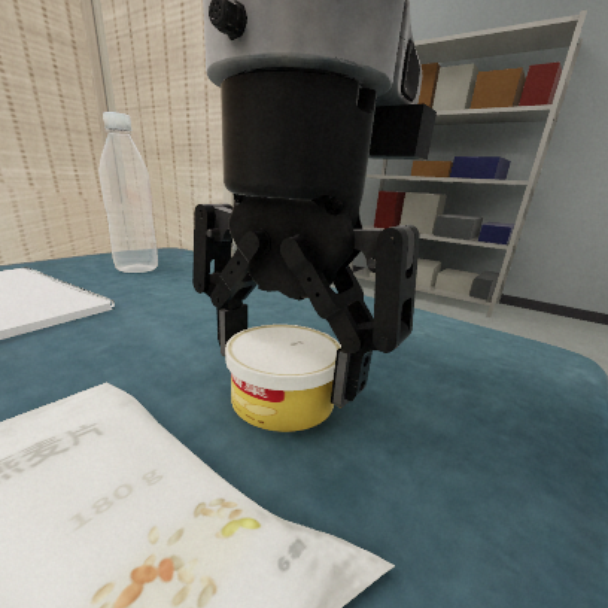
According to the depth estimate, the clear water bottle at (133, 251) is 49.7 cm from the camera.
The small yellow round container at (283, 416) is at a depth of 19.6 cm.
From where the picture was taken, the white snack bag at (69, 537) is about 11.0 cm away.
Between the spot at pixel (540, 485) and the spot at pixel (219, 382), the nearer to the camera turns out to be the spot at pixel (540, 485).
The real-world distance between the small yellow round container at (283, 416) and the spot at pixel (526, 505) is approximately 12.9 cm.
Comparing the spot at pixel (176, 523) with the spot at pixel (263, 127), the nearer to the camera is the spot at pixel (176, 523).
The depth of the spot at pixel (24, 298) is 35.8 cm.
